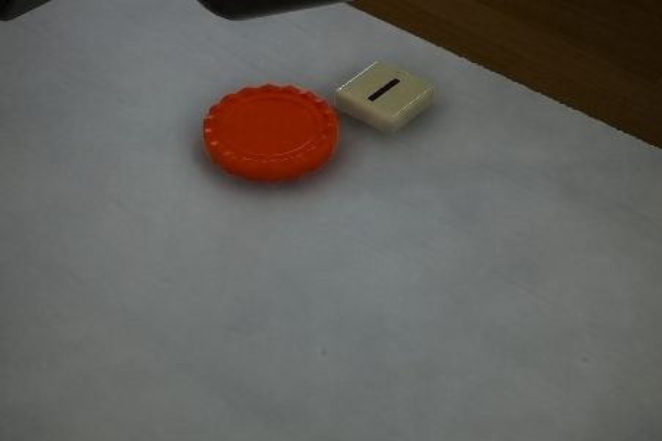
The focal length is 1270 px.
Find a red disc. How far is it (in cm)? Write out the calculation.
Position in the image: (305, 125)
Edge pixels: (202, 133), (338, 133)
Apparent size = 338 - 202 = 136 px
Real size ≈ 3.2 cm
Distance = focal length × real size / apparent size = 1270 × 3.2 / 136 = 29.9 cm
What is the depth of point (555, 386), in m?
0.26
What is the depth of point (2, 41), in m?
0.34
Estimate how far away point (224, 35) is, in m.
0.34
